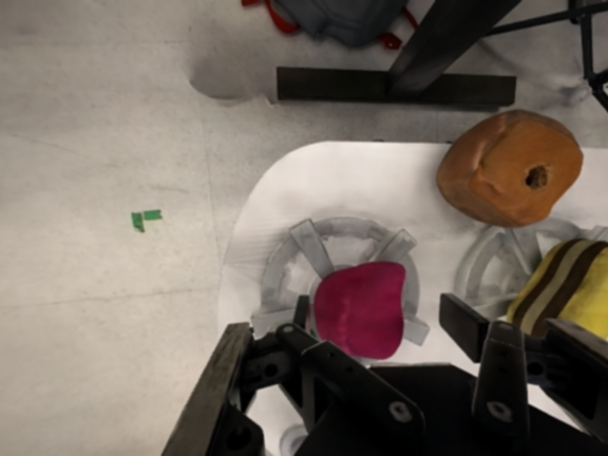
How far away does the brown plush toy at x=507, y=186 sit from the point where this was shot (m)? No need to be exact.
~0.14 meters.
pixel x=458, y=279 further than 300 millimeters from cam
No.
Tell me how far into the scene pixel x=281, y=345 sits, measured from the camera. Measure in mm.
~102 millimeters.
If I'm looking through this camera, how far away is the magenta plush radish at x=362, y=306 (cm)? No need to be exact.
~14 centimeters.
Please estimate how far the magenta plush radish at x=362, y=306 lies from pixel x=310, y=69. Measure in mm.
~591 millimeters.
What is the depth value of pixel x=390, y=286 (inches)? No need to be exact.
~6 inches.
